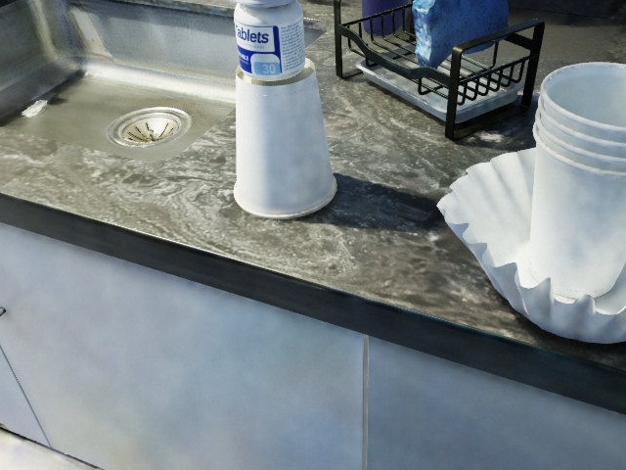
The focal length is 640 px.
The distance between the lens and the black sponge holder at pixel (x=459, y=49) is 54.8 cm.
The direct distance between the sink strainer at pixel (x=156, y=127) and the white pill bottle at pixel (x=275, y=35) works out to 60.2 cm.
Of the two, the white pill bottle at pixel (x=275, y=35) and the sink strainer at pixel (x=156, y=127), the farther is the sink strainer.
The actual distance between the black sponge holder at pixel (x=459, y=49) and the spot at (x=325, y=91) is close to 18.7 cm.
The spot at (x=141, y=136) is at a depth of 99.5 cm.
